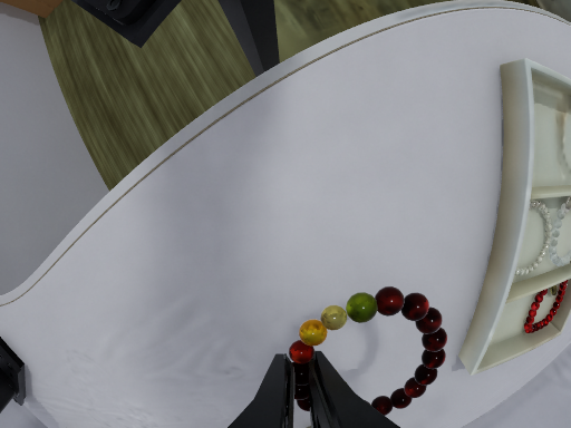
Q: The clear bead bracelet at pixel (553, 259) — depth, in centimeters? Answer in JSON.
A: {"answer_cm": 13.9}
Q: What's the sideways correction so the jaws line up with the clear bead bracelet at pixel (553, 259), in centimeters? Answer in JSON. Use signs: + is right.
A: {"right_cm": 21.7}
Q: Give the lateral move that would center the gripper on the white bead bracelet at pixel (539, 205). (Unit: centimeters) Answer in JSON. Count right as positive.
A: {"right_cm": 17.4}
